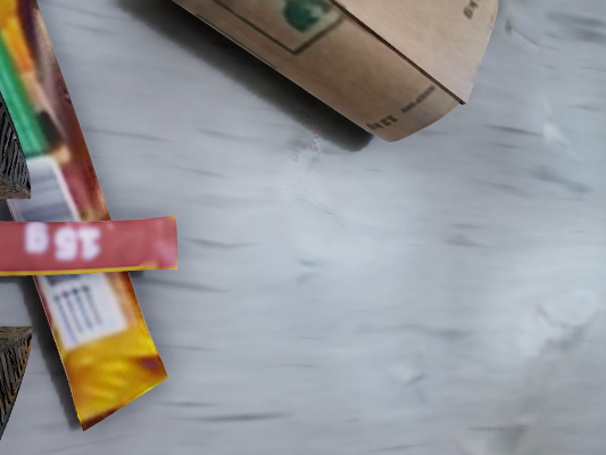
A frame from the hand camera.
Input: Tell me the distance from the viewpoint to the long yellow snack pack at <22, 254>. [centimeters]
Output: 21.6 cm
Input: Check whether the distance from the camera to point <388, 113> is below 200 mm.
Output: No
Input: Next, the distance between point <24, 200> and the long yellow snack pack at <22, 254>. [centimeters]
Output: 2.0 cm
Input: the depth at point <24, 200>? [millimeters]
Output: 225 mm
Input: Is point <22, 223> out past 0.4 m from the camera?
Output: No
